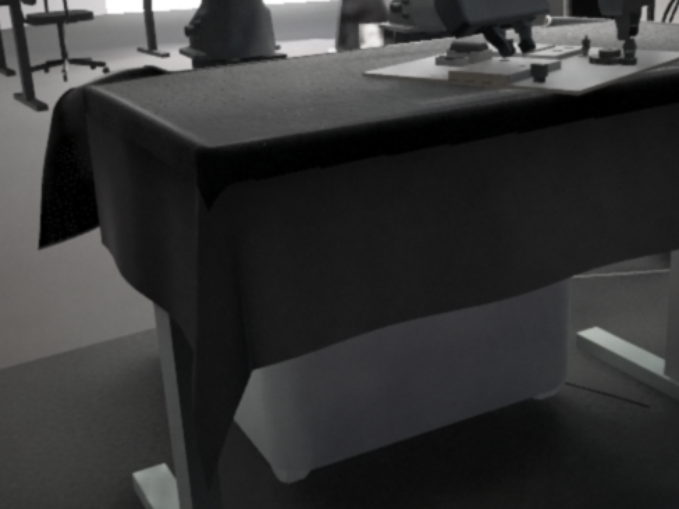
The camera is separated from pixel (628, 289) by 2.65 m.
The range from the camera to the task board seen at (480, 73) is 1.33 m.
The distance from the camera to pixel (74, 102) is 1.60 m.
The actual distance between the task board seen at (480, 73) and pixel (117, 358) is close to 1.43 m.
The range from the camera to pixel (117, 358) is 2.41 m.
